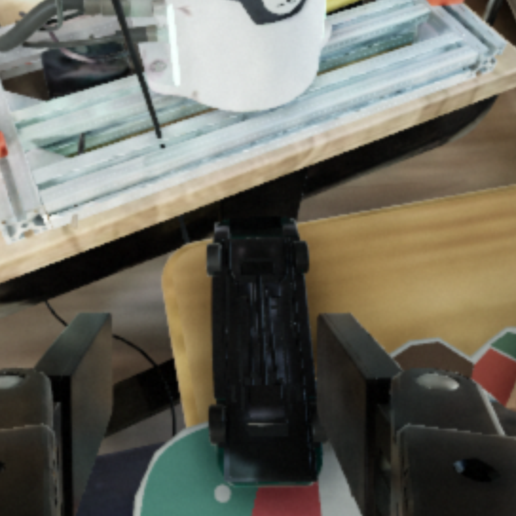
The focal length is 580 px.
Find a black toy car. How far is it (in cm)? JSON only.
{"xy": [257, 277], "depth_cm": 15.2}
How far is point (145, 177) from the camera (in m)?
0.49
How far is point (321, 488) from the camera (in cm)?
13.6
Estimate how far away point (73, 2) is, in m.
0.51
